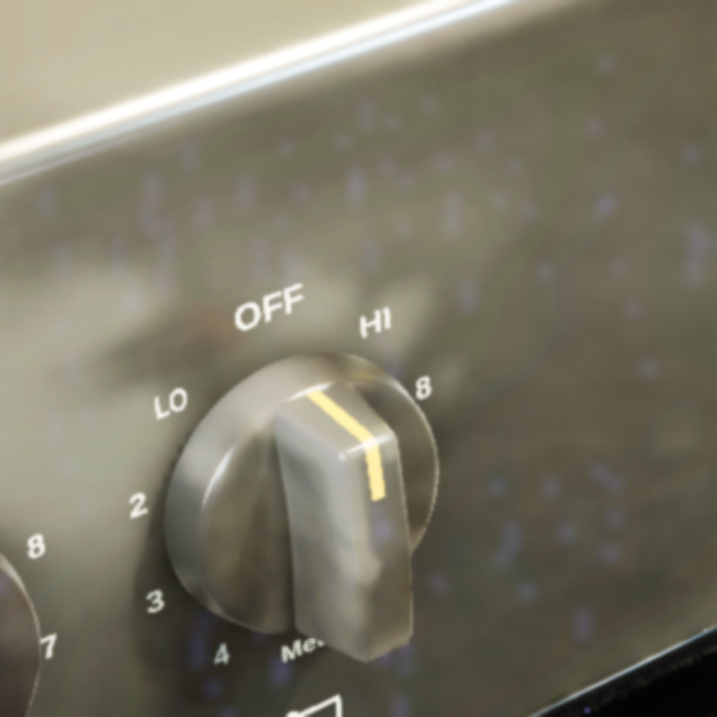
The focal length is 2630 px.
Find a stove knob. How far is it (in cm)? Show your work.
Location: (351, 484)
Edge pixels: (278, 632), (325, 351)
Size in pixels = √((325 - 278)² + (632 - 351)²) = 285 px
Real size ≈ 4.7 cm
Distance from the camera = focal length · real size / size in pixels = 2630 · 4.7 / 285 = 43.4 cm
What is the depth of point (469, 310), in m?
0.436
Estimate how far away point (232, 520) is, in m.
0.410
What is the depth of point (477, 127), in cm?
42.2
